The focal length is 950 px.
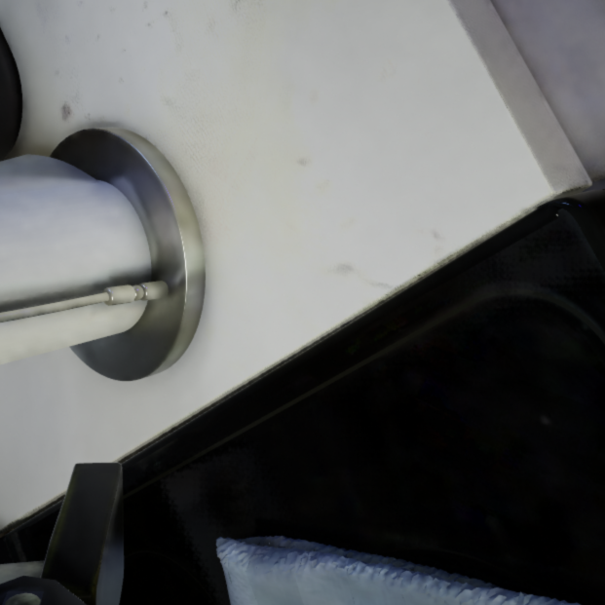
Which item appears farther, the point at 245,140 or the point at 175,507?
the point at 175,507

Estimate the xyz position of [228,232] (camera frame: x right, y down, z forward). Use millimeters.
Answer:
(-44, -42, 564)

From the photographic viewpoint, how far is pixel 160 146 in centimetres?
59.2

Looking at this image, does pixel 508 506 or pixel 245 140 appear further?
pixel 245 140

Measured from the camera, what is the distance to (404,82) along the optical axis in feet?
1.508

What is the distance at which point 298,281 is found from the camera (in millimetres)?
533

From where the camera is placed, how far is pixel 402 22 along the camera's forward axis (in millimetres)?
453

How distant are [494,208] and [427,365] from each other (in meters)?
0.092

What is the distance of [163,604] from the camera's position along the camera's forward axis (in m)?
0.683

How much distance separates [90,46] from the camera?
2.035ft

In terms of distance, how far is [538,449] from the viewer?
1.489ft

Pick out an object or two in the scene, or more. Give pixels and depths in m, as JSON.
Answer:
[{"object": "paper towel holder", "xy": [182, 255], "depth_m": 0.571}]

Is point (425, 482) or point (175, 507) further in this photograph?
point (175, 507)

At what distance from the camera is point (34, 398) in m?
0.752

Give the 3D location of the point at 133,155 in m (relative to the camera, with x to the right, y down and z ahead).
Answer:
(-0.105, -0.092, 0.585)

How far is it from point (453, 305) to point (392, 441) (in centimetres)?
8.9

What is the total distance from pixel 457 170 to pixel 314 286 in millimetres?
115

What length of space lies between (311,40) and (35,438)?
426 millimetres
